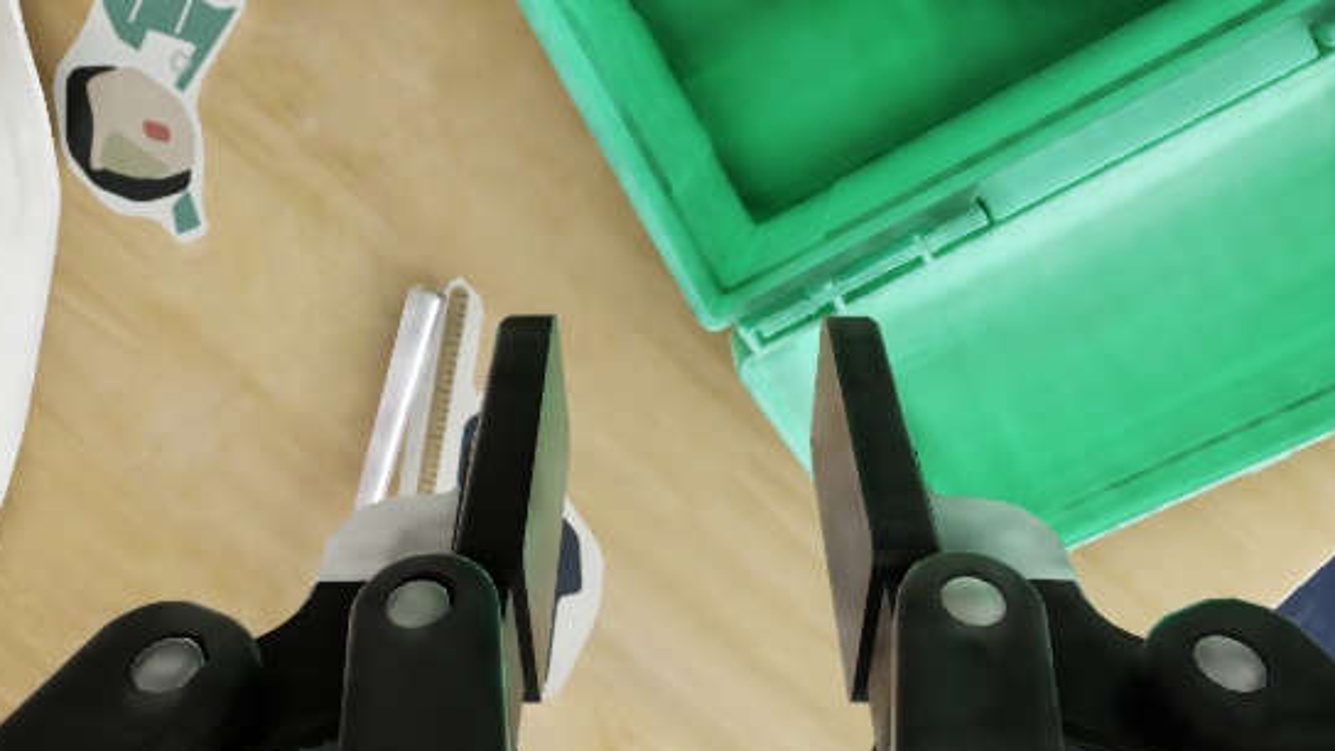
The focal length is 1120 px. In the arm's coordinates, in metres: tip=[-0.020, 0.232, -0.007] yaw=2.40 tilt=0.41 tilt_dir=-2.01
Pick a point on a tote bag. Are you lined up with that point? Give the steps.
Tote bag: pixel (11, 249)
Where the gripper would land: (724, 293)
Error right in the image ≈ -0.160 m
Error up in the image ≈ -0.004 m
Image right, in the arm's axes = (cos(yaw), sin(yaw)) = (cos(2.40), sin(2.40)) = (-0.737, 0.675)
Image up, in the arm's axes = (-sin(yaw), cos(yaw)) = (-0.675, -0.737)
Move = error right * image right + error up * image up = -0.160 * (-0.737, 0.675) + (-0.004) * (-0.675, -0.737) = (0.121, -0.105) m
Target = tip + move = (-0.020, 0.232) + (0.121, -0.105) = (0.101, 0.127) m
Distance to move = sqrt(0.121^2 + (-0.105)^2) = 0.160 m
Lined up (within 0.02 m)? 0.160 >= 0.02, so no
